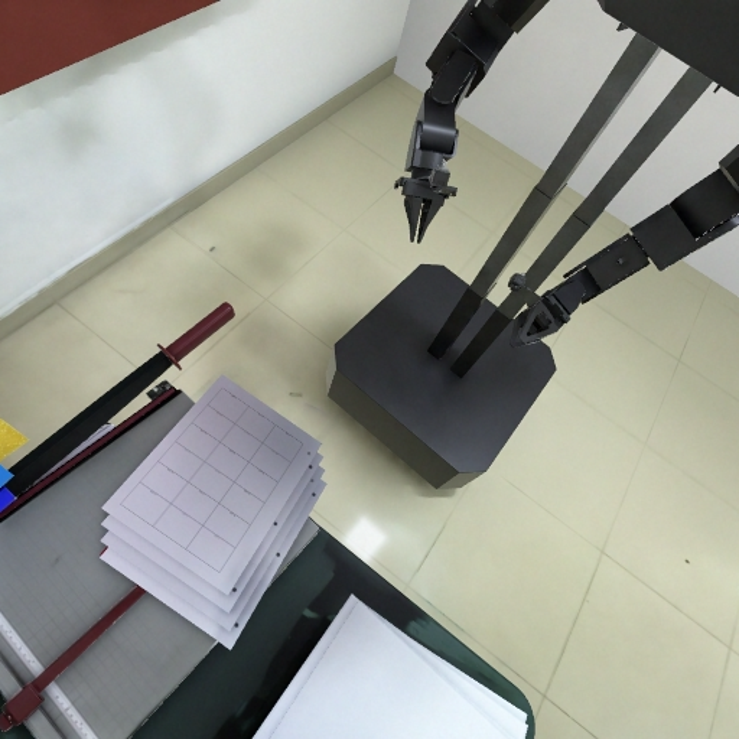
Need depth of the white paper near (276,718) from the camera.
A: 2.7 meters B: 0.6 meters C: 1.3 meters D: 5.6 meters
B

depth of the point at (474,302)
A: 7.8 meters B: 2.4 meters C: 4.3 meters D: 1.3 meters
D

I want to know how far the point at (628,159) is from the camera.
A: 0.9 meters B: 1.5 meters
A

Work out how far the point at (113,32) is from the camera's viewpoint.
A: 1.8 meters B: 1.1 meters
B

